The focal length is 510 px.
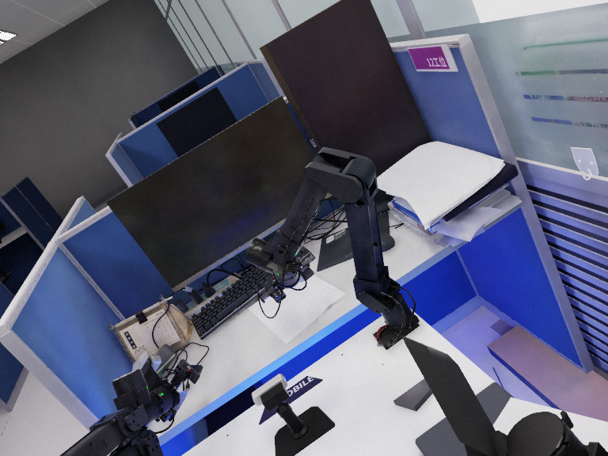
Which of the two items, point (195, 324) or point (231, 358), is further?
point (195, 324)

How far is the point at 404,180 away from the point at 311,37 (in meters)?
0.501

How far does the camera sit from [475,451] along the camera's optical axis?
50.3 cm

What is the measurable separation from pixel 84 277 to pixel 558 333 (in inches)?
61.33

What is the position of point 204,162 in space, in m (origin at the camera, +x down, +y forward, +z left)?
(-0.198, 1.540, 0.302)

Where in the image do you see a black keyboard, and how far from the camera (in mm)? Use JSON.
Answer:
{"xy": [209, 313], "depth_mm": 1613}

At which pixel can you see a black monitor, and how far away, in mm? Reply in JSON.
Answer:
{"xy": [261, 161], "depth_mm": 1579}

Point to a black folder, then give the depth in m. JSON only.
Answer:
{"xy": [492, 185], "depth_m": 1.263}

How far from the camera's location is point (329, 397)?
1061mm

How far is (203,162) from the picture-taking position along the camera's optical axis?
1.539m

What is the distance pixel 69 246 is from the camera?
165.8 centimetres

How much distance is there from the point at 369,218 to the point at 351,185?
0.290ft

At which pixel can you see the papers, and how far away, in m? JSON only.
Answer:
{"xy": [433, 190], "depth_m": 1.355}

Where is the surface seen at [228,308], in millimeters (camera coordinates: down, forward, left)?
(250, 1579, 235)

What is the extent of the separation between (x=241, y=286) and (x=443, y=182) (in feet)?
2.347

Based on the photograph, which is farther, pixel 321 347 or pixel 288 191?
pixel 321 347

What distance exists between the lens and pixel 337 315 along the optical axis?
1.316m

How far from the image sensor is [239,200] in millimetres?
1601

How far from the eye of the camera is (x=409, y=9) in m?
1.418

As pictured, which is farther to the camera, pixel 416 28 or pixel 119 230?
pixel 119 230

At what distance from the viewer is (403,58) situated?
58.99 inches
